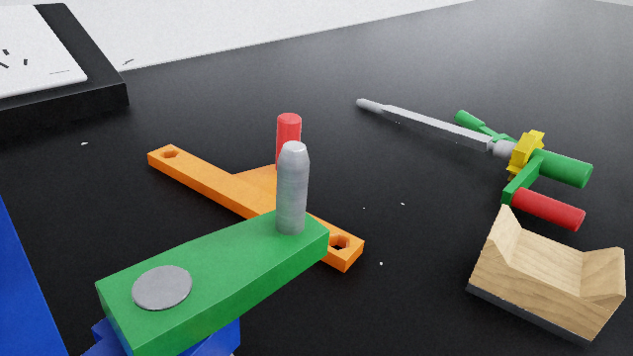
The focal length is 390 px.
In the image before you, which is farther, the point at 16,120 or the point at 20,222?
the point at 16,120

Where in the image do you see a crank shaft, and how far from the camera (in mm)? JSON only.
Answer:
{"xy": [528, 151], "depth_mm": 280}

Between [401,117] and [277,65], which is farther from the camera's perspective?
[277,65]

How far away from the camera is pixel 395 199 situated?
0.878 ft

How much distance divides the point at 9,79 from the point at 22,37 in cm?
4.7

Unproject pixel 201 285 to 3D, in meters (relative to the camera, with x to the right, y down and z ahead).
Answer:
(-0.029, 0.027, 0.098)

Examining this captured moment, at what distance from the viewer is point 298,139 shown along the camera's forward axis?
258mm

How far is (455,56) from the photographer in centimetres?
61.9

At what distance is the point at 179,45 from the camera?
18.69 inches

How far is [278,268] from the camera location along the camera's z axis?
0.350 feet

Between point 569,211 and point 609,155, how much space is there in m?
0.17

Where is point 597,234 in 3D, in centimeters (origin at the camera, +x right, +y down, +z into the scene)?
(18.4, 3.7, 25.4)

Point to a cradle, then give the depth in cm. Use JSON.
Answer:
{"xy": [567, 293], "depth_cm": 17.2}

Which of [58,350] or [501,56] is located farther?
[501,56]

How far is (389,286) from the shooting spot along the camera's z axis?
0.20 metres

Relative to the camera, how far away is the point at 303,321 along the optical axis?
0.584 feet

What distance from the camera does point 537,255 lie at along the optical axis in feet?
0.63

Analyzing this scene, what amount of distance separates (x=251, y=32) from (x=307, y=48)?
8.3cm

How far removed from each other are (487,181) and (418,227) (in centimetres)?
9.2
